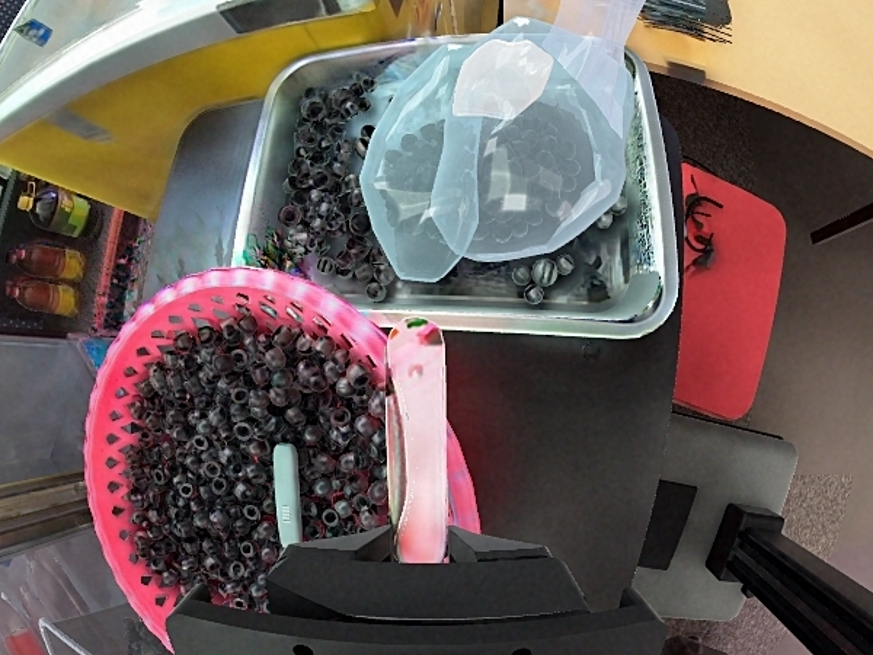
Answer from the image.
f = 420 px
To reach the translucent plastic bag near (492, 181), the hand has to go right.
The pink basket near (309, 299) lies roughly 13 cm from the fingertips.
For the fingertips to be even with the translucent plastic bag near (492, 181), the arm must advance 8 cm.
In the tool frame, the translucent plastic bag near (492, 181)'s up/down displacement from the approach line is 17 cm up.
